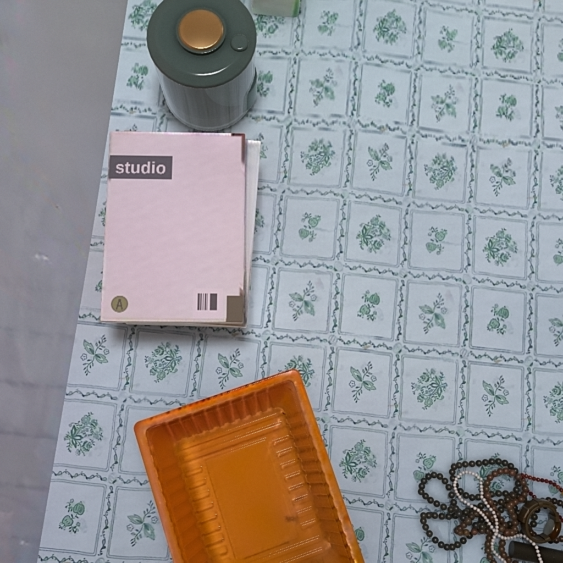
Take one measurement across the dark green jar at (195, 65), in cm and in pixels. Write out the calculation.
Physical size ≈ 12.3 cm
Endpoints: (153, 65), (254, 65)
Size in the image = 254 − 153 = 101 px
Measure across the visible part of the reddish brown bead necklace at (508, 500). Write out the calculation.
Physical size ≈ 4.9 cm
Endpoints: (491, 508), (527, 493)
Size in the image = √((527 − 491)² + (508 − 493)²) = 39 px
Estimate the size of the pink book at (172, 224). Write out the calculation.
Physical size ≈ 23.5 cm
Endpoints: (171, 323), (174, 132)
Size in the image = √((174 − 171)² + (323 − 132)²) = 191 px
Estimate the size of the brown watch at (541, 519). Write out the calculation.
Physical size ≈ 4.8 cm
Endpoints: (520, 526), (558, 514)
Size in the image = √((558 − 520)² + (526 − 514)²) = 40 px
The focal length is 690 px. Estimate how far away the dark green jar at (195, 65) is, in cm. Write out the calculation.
Depth = focal length × physical size / size in the image = 690 × 12.3 / 101 = 84.0 cm
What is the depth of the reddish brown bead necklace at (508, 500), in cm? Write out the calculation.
Depth = focal length × physical size / size in the image = 690 × 4.9 / 39 = 86.7 cm
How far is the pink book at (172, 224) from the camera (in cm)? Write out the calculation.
Depth = focal length × physical size / size in the image = 690 × 23.5 / 191 = 84.9 cm
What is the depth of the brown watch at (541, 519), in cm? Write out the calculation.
Depth = focal length × physical size / size in the image = 690 × 4.8 / 40 = 82.8 cm
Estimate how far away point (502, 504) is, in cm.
86.6
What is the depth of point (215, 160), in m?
0.84
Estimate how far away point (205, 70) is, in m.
0.81
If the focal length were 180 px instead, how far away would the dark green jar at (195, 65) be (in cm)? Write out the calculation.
Depth = focal length × physical size / size in the image = 180 × 12.3 / 101 = 21.9 cm
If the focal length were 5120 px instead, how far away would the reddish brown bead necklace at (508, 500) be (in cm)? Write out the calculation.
Depth = focal length × physical size / size in the image = 5120 × 4.9 / 39 = 643.3 cm
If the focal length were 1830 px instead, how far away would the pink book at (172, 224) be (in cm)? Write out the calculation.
Depth = focal length × physical size / size in the image = 1830 × 23.5 / 191 = 225.2 cm
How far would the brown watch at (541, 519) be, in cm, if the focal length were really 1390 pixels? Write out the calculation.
Depth = focal length × physical size / size in the image = 1390 × 4.8 / 40 = 166.8 cm
